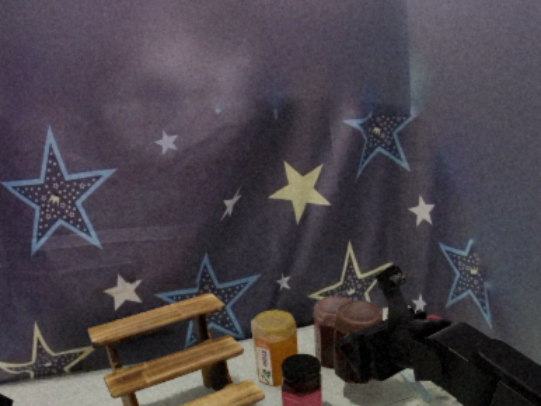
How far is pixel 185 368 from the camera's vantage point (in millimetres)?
571

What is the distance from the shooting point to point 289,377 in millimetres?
580

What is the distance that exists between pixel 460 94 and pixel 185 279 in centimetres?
57.5

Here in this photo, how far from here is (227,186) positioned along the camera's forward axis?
2.489 ft

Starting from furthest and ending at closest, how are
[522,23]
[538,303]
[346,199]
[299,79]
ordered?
1. [346,199]
2. [299,79]
3. [538,303]
4. [522,23]

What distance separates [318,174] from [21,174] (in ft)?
1.659

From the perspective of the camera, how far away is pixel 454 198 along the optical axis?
0.756m

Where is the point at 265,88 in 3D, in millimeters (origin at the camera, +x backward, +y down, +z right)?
(-748, -194, -9)

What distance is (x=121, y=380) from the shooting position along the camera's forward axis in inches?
21.65

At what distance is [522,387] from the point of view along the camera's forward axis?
0.360 meters

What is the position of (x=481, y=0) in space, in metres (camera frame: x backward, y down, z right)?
(-0.610, -0.329, 0.324)

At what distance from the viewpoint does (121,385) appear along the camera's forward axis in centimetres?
53.7

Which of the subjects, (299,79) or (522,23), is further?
(299,79)

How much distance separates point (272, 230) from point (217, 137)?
197mm

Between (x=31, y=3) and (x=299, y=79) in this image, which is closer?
(x=31, y=3)

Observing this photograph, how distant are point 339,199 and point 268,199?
134mm

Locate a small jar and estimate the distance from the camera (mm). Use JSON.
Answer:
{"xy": [293, 399], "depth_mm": 586}

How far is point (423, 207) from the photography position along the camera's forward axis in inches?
33.19
